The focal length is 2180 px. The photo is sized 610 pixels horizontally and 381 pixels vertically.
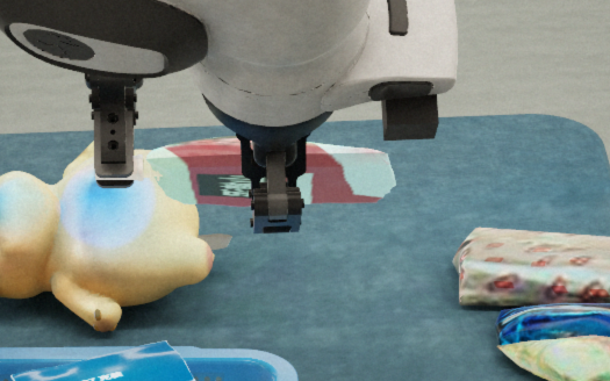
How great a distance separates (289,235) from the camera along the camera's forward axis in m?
1.804

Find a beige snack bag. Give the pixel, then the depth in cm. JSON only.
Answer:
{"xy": [499, 267], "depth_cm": 168.5}

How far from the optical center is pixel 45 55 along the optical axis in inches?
38.24

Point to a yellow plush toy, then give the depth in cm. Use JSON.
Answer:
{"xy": [63, 246], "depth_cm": 165.5}

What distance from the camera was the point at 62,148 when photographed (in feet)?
6.399

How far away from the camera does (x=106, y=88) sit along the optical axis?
1222 millimetres

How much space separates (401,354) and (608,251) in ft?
0.630

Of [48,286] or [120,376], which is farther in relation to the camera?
[48,286]

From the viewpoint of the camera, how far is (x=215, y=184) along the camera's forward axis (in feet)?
4.088

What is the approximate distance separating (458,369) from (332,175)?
1.385 ft

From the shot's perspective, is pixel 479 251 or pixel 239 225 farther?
pixel 239 225

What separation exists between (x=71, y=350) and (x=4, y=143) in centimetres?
54.2

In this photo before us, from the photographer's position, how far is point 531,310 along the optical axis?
164.9cm

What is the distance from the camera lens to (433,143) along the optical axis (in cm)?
194.8

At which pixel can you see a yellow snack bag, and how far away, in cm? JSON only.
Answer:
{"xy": [587, 369], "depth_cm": 157.3}

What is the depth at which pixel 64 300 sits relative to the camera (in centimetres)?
166.9

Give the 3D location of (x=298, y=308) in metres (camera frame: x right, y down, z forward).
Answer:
(-0.005, 0.092, 1.701)

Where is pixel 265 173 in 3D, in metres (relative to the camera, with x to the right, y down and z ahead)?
(-0.021, -0.009, 1.150)

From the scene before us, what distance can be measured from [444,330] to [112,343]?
0.833ft

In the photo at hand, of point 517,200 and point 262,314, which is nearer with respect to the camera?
point 262,314
